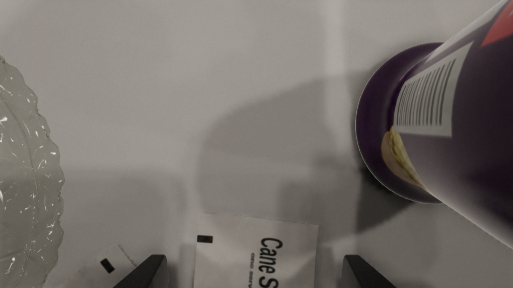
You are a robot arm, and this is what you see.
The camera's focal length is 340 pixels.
Is the gripper lined up with the point at (78,146) to within 3cm?
Options: No | Yes
Answer:
No
Is the gripper lined up with the point at (402,202) to within 2cm?
Options: No | Yes
Answer:
No
Is the gripper lined up with the point at (352,227) to within 5cm?
Options: Yes | No
Answer:
Yes
Along the approach axis only, how far from the fingertips to the point at (78,146)?
Options: 1cm | 2cm
Answer:
2cm
Let me know the depth of the point at (352,227).
Options: 11cm | 18cm
Answer:
11cm
